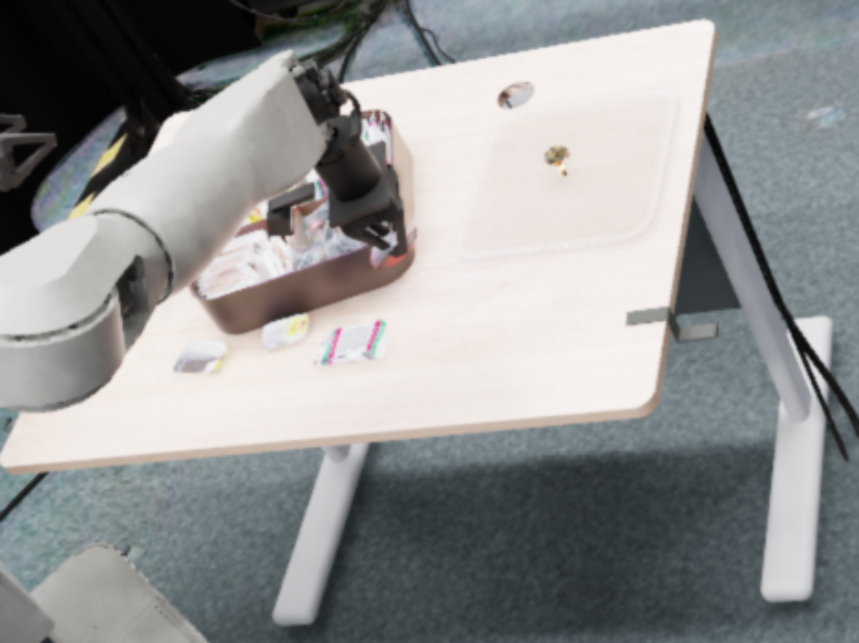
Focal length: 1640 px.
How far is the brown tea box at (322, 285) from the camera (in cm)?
186.1
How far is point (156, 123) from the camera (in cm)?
341.1
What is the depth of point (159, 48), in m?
3.54
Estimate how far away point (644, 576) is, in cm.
222.1
